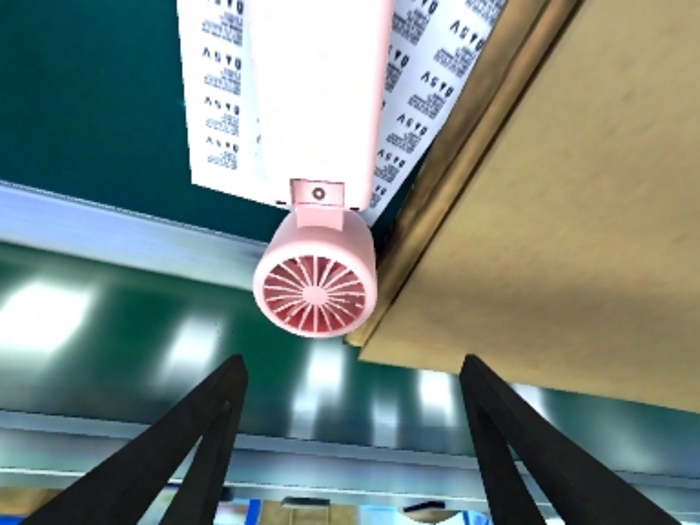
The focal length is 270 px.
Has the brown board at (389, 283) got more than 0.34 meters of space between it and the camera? nope
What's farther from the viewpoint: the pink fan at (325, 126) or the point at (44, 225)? I'd go with the point at (44, 225).
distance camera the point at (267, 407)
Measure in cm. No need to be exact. About 43 centimeters from the camera.
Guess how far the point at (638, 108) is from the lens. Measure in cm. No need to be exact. 10 centimeters from the camera.
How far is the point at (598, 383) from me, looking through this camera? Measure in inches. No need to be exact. Maybe 11 inches.
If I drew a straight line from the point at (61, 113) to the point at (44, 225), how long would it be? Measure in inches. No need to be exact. About 3 inches.
